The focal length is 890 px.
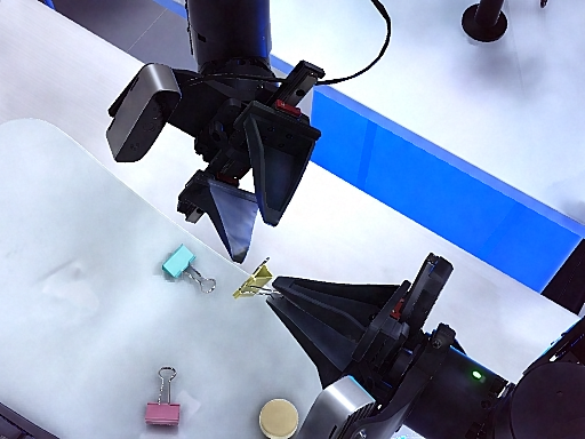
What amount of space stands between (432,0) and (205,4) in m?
0.397

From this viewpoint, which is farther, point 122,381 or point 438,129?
point 438,129

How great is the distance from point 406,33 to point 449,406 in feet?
1.694

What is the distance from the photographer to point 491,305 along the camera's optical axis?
82.4 centimetres

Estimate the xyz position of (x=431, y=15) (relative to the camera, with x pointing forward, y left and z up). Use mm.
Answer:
(957, -149, 218)

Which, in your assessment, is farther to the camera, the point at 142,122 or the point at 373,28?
the point at 373,28

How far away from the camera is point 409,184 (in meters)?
1.269

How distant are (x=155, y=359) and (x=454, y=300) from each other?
282 millimetres

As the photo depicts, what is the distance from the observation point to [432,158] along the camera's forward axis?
118.4cm

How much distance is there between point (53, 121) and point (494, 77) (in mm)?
451

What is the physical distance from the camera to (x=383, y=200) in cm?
134.8

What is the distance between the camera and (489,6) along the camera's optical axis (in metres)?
0.908

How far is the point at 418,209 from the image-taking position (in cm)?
131.0

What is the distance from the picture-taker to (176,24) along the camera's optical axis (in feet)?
6.175

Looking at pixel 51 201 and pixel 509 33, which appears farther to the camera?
pixel 509 33

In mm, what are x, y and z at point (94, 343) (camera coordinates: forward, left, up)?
(727, 161, -101)

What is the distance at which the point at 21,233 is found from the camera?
0.767m
